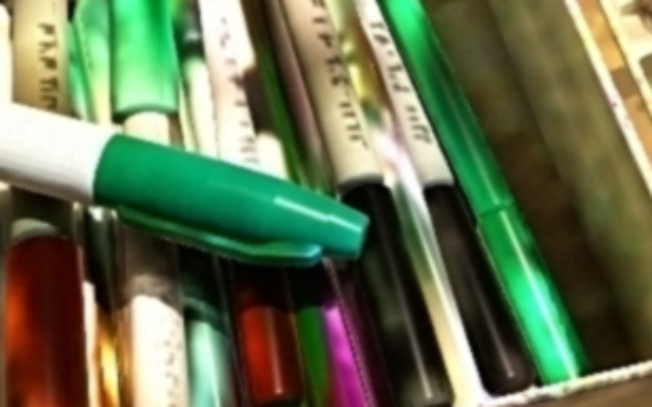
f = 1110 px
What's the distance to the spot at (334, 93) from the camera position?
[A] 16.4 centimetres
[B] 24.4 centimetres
B
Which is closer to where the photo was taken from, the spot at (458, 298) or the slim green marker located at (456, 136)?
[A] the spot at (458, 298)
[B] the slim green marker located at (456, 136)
A
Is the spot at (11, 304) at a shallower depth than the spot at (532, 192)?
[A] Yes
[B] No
A
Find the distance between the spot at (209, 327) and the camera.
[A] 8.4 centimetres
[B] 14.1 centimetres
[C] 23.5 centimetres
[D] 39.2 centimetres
C
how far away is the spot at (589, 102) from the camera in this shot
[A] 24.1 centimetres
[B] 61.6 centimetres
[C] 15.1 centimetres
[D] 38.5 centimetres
A
